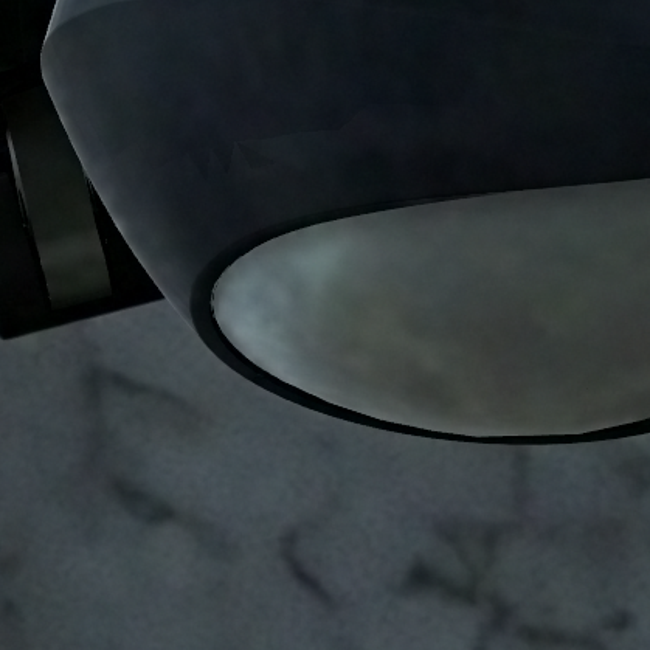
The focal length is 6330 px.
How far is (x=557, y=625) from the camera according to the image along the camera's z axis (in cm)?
124.7

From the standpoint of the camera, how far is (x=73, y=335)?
1.269 m

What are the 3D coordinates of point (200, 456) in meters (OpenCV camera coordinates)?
(-0.025, 0.026, 1.259)

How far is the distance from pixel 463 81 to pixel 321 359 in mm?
50

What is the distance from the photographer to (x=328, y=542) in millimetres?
1252

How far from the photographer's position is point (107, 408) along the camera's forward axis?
1263mm

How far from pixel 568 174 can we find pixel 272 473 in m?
0.582

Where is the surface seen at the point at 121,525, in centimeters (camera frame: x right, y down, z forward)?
(-4.0, 4.0, 125.2)

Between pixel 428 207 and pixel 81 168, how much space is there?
231 mm

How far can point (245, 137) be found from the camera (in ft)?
2.265

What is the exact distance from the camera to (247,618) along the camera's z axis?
1245 mm

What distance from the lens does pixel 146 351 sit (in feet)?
4.162

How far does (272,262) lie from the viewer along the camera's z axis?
70.0 cm

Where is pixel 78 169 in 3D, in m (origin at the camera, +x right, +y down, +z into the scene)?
(-0.036, -0.022, 0.913)

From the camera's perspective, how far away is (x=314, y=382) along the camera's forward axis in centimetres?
72.3
